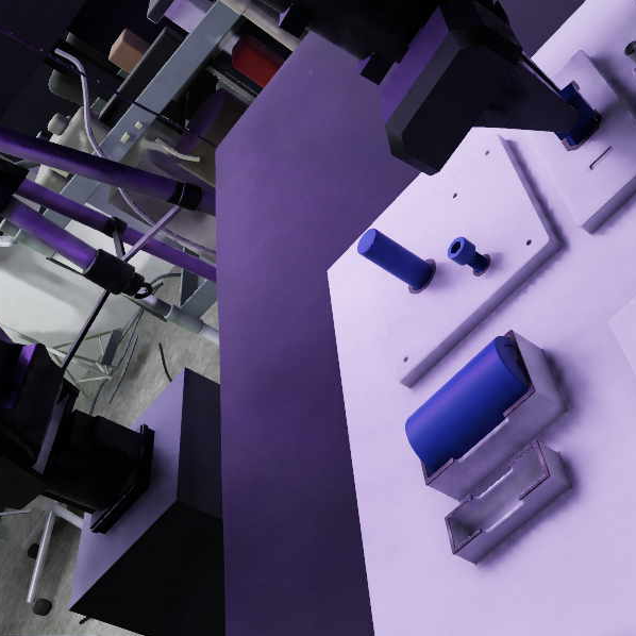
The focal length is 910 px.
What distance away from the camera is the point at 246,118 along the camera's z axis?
969mm

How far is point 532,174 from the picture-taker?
0.469m

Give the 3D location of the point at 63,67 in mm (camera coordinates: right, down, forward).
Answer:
(-492, -486, 1772)

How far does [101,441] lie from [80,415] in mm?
29

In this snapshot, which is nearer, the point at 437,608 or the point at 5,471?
the point at 437,608

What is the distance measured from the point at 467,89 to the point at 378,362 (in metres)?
0.214

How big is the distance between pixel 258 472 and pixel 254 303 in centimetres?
17.0

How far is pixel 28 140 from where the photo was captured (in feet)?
3.130

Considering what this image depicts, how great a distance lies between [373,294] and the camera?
54.9 centimetres

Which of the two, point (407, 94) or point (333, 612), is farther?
point (333, 612)

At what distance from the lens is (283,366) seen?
2.024ft

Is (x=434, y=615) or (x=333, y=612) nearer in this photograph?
(x=434, y=615)

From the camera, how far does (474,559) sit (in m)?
0.373

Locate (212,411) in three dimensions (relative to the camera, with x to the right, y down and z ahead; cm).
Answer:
(-8.4, 7.4, 75.3)

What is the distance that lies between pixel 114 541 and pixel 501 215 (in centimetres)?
41.4

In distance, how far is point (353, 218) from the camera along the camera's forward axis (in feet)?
2.089

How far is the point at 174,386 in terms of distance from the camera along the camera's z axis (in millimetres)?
765
